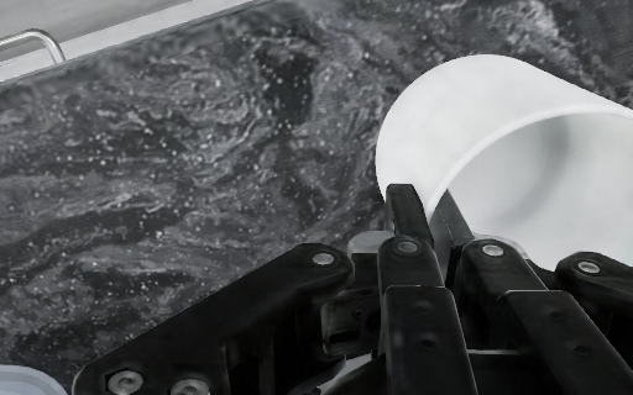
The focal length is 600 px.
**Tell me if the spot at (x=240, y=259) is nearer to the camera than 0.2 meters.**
no

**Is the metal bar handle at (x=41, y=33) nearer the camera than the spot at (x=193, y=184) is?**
no

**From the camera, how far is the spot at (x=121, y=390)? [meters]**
Around 0.085 meters.

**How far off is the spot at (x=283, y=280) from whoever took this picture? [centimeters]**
Roughly 11.4 centimeters.

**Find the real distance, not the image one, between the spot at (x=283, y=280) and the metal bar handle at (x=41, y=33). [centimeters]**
Estimated: 34.4 centimeters.

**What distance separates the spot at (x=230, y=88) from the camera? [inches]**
The camera is 11.0 inches from the spot at (x=230, y=88).

